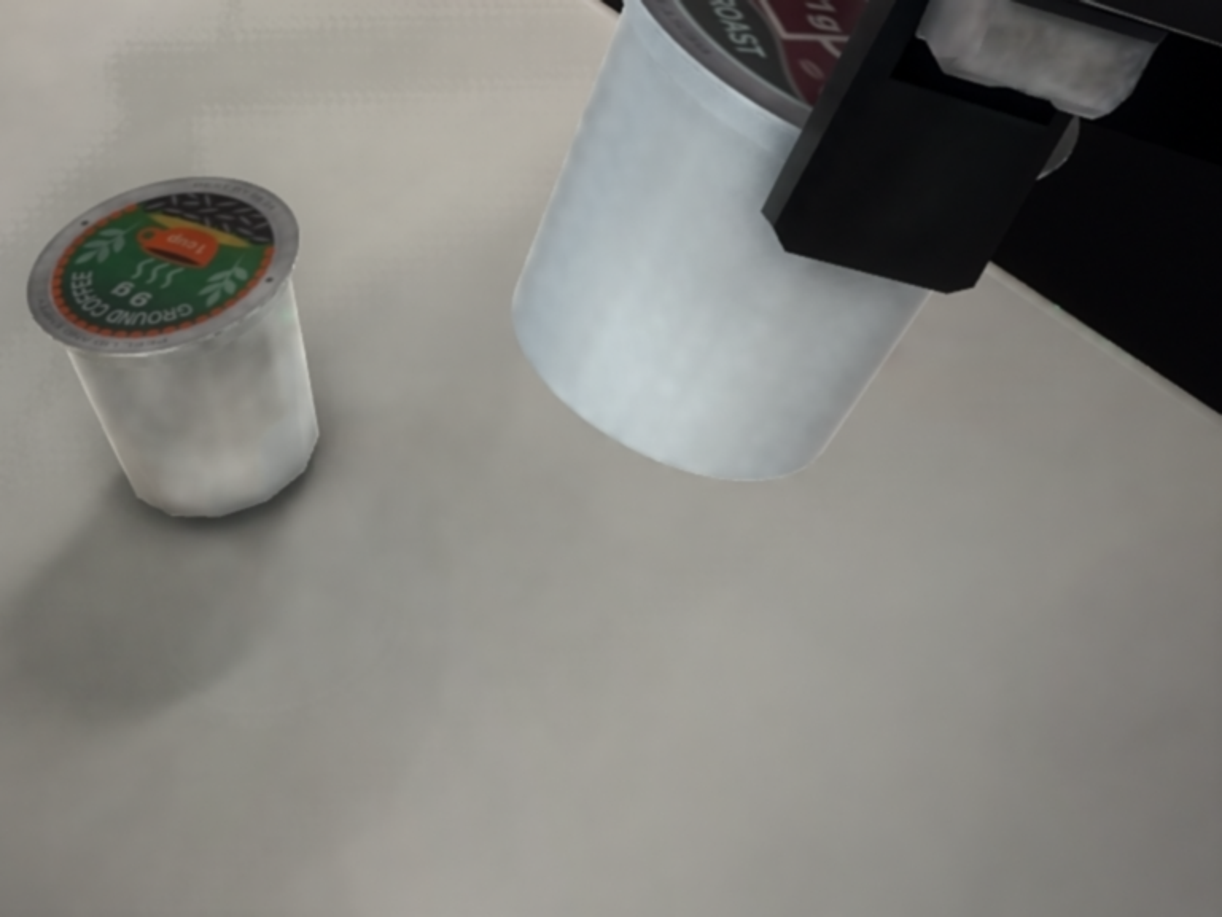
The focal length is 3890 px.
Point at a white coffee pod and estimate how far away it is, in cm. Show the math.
Position in the image: (202, 320)
Endpoints: (155, 181), (186, 515)
Apparent size = sqrt((186 - 155)^2 + (515 - 181)^2) = 335 px
Actual size ≈ 6.2 cm
Distance from the camera = focal length * actual size / apparent size = 3890 * 6.2 / 335 = 72.0 cm
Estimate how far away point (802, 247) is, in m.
0.36
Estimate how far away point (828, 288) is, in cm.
38.2
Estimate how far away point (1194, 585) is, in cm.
64.7
